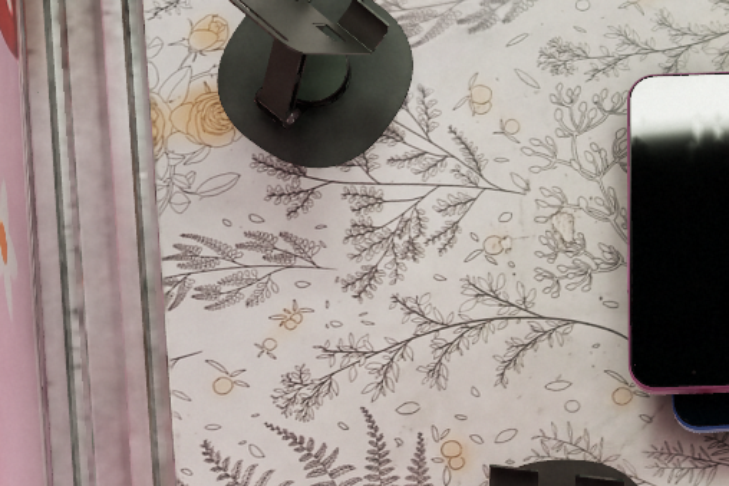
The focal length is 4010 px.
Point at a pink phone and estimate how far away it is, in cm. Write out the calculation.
Location: (723, 228)
Edge pixels: (706, 71), (712, 392)
Span in pixels = sqrt((712 - 706)^2 + (392 - 71)^2) = 321 px
Actual span ≈ 14.8 cm
Distance = focal length * actual span / span in pixels = 4010 * 14.8 / 321 = 184.9 cm
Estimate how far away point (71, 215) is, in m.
1.855
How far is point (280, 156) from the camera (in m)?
1.791
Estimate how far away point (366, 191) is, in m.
1.788
